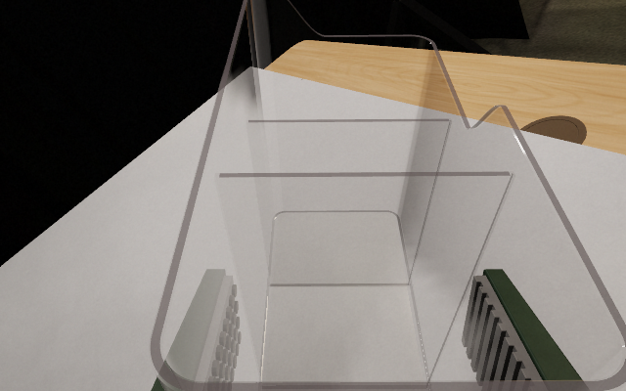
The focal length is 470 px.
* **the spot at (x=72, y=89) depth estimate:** 138 cm
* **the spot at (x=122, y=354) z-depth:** 37 cm
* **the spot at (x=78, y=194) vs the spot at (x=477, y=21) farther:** the spot at (x=477, y=21)
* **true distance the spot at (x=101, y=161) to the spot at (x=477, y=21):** 139 cm
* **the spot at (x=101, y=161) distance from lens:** 149 cm
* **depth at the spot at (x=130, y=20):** 142 cm
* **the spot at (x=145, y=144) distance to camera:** 155 cm
